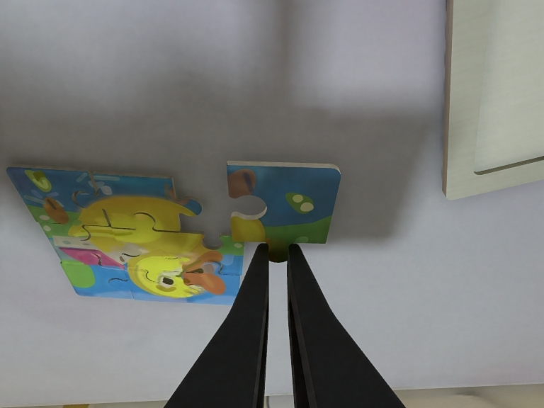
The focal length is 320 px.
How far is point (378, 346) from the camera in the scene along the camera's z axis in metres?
0.221

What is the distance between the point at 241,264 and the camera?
0.507ft

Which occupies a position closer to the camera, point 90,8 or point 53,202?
point 90,8

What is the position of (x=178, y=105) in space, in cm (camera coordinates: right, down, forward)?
(-3.0, -3.2, 10.2)

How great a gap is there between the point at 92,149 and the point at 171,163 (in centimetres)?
2.8

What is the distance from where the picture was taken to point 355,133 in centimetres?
10.9

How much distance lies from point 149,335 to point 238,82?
184 mm

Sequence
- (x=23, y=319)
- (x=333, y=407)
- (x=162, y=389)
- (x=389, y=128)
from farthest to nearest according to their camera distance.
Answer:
(x=162, y=389)
(x=23, y=319)
(x=389, y=128)
(x=333, y=407)

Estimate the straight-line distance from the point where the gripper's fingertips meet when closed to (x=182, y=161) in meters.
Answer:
0.049

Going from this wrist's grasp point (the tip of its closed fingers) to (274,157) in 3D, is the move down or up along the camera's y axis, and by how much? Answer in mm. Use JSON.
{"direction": "up", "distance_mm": 34}

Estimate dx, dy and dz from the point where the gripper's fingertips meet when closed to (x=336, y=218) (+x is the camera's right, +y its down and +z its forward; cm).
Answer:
(2.6, -1.1, 3.0)

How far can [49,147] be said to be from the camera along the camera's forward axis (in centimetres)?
11.3

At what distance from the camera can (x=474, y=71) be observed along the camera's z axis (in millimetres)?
90

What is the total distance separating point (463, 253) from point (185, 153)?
13.6 centimetres

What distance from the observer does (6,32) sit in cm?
8.8

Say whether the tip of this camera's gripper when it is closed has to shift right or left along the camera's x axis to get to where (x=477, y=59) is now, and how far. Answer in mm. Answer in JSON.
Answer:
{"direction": "right", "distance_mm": 55}

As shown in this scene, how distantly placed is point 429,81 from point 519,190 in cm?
6.7

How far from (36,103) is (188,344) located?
177 millimetres

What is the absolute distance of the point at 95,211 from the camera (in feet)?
0.428

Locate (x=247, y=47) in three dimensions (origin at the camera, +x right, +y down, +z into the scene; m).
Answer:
(-0.007, -0.045, 0.090)

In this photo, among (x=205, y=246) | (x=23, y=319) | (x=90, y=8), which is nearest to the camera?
(x=90, y=8)

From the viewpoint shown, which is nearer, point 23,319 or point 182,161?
point 182,161

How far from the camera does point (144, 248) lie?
14.6cm

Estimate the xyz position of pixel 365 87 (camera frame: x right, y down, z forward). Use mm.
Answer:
(29, -36, 98)

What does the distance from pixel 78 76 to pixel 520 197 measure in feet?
0.549

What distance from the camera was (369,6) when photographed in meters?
0.083

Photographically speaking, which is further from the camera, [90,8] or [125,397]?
[125,397]
